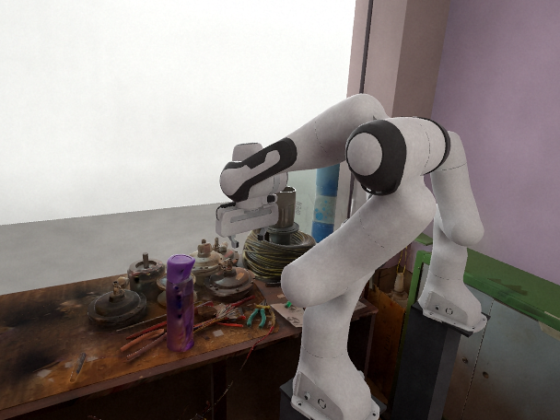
(1) Can you tell me which is farther away, the motor housing at (x=138, y=272) or the dark grey spool at (x=276, y=238)?
Solution: the dark grey spool
(2) What is the depth value of the spot at pixel (x=321, y=221)? [m]
Solution: 2.39 meters
(3) what is distance between the dark grey spool at (x=276, y=238) and the motor housing at (x=138, y=272)
[m]
Solution: 0.57 meters
(4) Would the spot at pixel (x=345, y=398) be more than 1.2 meters from the camera in this shot?
Solution: no
(5) What's the distance to the spot at pixel (x=305, y=192) from the camera position? [m]
Solution: 3.29 meters
(6) distance from the spot at pixel (x=137, y=344) to the spot at pixel (x=305, y=192)? [m]
Solution: 2.41 meters
(7) what is distance of the spot at pixel (x=137, y=344) to the camera
[m]
Solution: 1.04 meters
